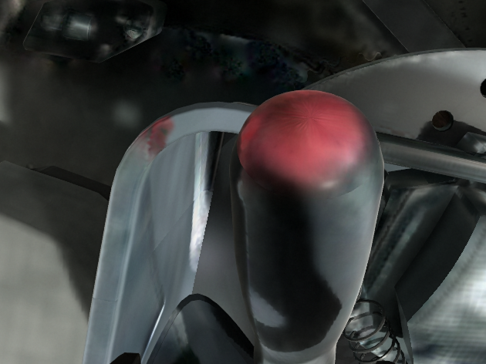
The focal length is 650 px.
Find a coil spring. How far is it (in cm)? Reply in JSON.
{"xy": [383, 340], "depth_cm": 18.2}
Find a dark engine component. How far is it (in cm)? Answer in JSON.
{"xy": [101, 37], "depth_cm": 37.9}
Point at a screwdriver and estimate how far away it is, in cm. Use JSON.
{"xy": [321, 225], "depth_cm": 9.9}
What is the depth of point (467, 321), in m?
0.161
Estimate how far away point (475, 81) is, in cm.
19.2
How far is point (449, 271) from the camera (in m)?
0.163
